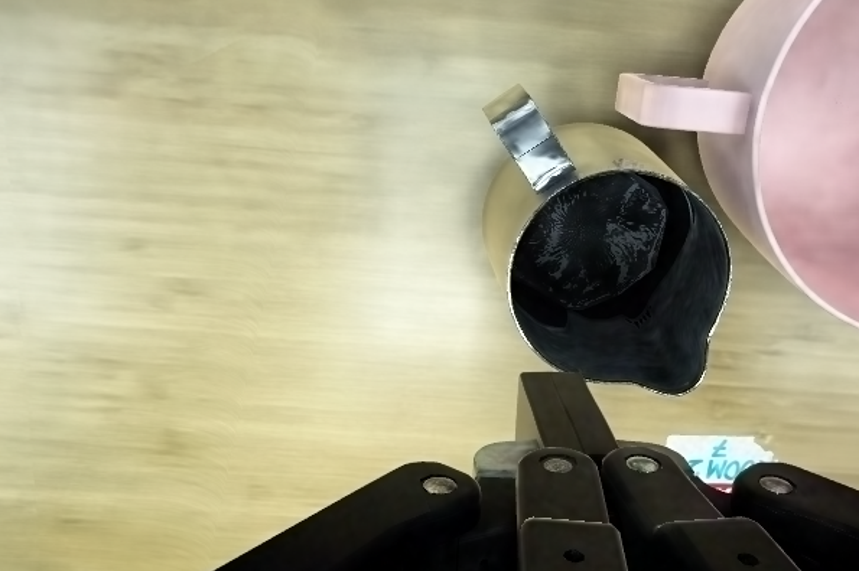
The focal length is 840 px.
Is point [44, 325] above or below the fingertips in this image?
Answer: above
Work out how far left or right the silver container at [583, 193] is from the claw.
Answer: 4.0cm to the right
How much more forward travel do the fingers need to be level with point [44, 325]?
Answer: 17.8cm
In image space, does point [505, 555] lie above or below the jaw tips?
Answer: below
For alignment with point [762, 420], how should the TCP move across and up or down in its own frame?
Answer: 12.4cm to the right and 8.5cm down
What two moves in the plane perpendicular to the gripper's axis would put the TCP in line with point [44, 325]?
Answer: 17.8cm to the left and 4.0cm down
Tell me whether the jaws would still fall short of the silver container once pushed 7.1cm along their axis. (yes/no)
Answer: yes
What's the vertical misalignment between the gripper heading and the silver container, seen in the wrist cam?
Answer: 1.5cm up
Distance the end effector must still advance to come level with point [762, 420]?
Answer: 17.0cm
